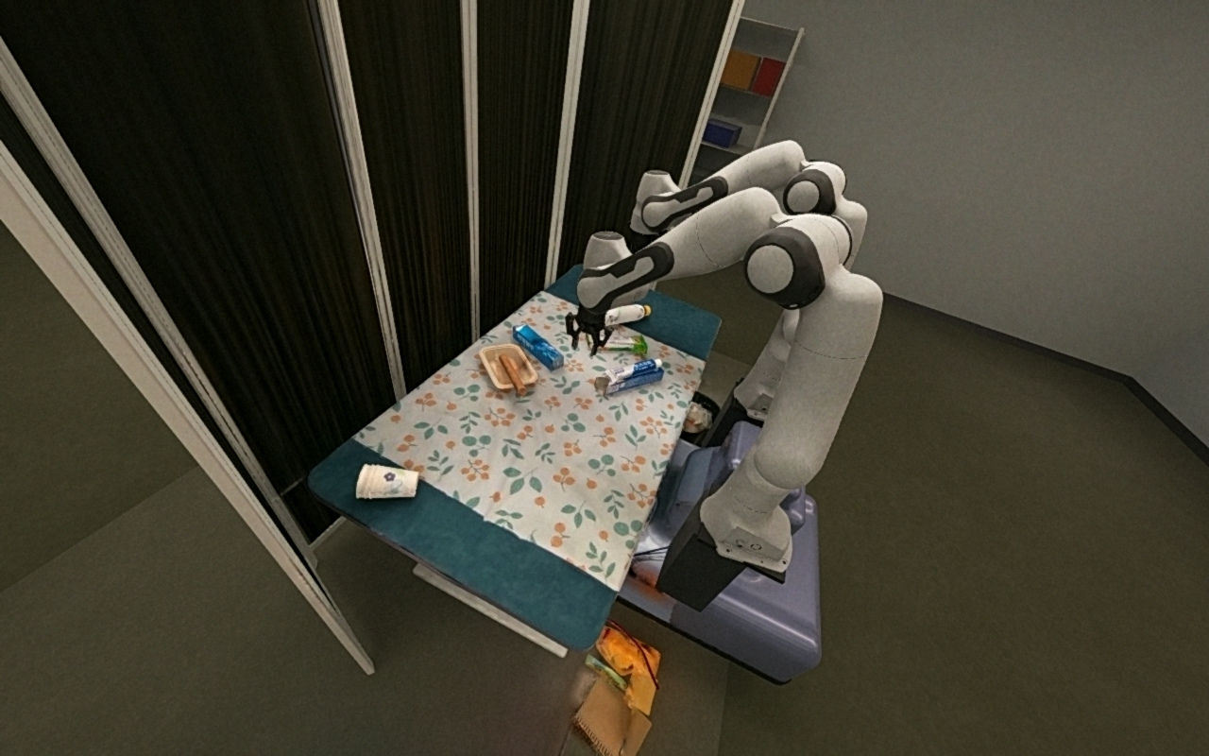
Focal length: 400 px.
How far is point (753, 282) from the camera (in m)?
0.585
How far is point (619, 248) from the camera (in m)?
0.889
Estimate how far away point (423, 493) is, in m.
0.872
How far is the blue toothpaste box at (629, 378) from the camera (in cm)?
132.0
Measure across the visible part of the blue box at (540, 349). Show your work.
Real size ≈ 21.6 cm
Opposite edges: (513, 326), (561, 367)
Size in pixels = √((561 - 513)² + (367 - 326)²) = 63 px
